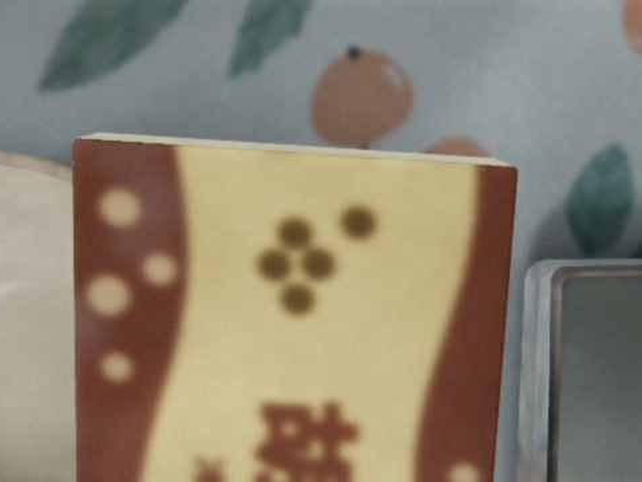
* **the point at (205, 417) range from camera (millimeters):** 135
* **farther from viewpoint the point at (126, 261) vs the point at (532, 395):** point at (532, 395)
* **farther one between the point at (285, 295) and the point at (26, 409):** point at (26, 409)
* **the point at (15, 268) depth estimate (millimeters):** 231
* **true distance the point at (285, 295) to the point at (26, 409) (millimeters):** 129
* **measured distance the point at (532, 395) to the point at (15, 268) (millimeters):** 123
